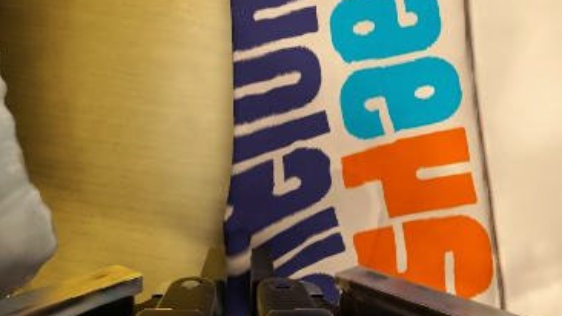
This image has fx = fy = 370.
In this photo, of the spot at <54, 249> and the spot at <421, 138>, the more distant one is the spot at <421, 138>.
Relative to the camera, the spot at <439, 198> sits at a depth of 13.8 cm.
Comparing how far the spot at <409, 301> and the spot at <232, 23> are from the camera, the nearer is the spot at <409, 301>.
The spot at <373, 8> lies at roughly 13.6 cm from the camera.
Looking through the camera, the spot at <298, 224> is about 13.3 cm away.
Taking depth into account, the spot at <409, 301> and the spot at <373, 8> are 10.2 cm apart.
